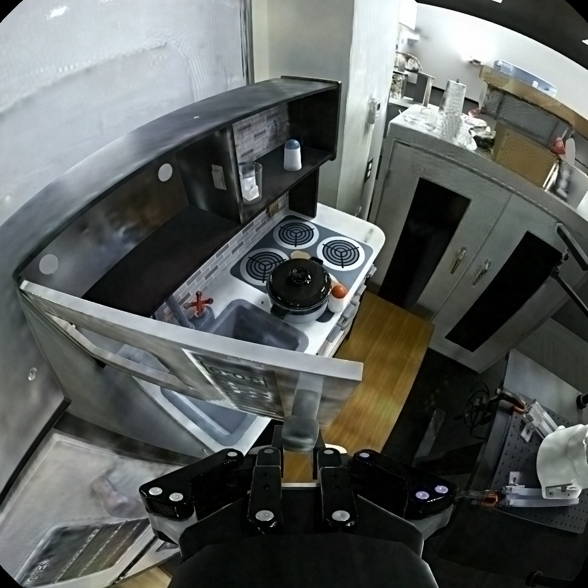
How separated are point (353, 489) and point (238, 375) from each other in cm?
8.7

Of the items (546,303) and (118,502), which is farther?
(546,303)

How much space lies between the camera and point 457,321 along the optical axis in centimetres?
116.0

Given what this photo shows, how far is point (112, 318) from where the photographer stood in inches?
5.02

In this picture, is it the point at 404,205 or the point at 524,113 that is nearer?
the point at 524,113

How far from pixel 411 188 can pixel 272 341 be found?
2.366 ft

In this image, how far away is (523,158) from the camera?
0.552 meters

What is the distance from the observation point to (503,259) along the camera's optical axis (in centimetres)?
81.3

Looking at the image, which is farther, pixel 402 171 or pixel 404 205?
pixel 404 205

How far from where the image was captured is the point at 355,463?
116mm

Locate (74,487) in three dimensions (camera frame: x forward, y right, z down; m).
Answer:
(0.098, -0.132, 0.117)

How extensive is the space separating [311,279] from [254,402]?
339mm

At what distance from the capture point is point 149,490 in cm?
8.0

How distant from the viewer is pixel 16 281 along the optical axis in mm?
145

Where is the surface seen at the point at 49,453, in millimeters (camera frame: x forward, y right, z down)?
(80, -119, 77)

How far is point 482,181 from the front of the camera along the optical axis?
2.251 feet

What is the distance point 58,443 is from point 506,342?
1498 mm
